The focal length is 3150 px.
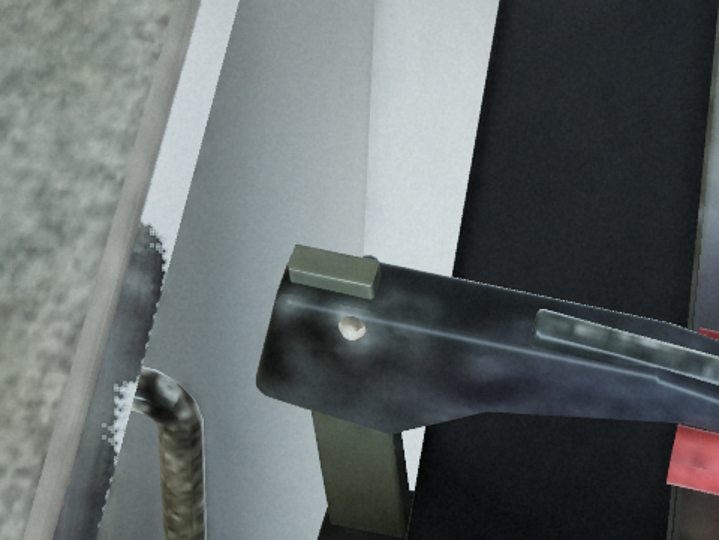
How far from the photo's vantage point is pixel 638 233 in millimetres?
569

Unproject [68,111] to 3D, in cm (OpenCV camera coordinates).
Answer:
(-4.0, -2.2, 43.5)

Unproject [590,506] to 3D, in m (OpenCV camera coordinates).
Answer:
(0.039, 0.040, 0.529)

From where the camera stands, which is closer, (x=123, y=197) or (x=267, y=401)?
(x=123, y=197)

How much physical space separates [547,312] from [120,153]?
0.100 meters

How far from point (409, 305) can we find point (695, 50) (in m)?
0.116

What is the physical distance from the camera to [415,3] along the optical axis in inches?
40.93

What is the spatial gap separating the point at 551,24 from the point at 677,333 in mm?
111

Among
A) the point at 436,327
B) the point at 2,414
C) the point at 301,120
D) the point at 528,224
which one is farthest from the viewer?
the point at 301,120

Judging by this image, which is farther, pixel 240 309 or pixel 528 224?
pixel 240 309

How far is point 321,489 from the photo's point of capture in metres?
1.080

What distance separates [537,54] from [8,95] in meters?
0.181

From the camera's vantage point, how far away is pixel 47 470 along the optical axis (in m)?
0.394

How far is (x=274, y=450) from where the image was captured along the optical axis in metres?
0.905

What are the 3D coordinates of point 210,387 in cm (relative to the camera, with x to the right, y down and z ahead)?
(-3.5, 2.7, 73.7)

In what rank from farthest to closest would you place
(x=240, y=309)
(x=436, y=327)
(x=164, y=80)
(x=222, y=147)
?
(x=240, y=309), (x=222, y=147), (x=436, y=327), (x=164, y=80)

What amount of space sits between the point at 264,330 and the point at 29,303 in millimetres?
423

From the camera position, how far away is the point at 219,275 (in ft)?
2.378

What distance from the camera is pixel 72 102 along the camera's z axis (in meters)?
0.436

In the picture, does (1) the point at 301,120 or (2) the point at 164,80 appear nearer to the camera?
(2) the point at 164,80

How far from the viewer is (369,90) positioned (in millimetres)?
1050

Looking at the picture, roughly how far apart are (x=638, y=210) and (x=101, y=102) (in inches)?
6.37

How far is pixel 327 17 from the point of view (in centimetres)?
88.3
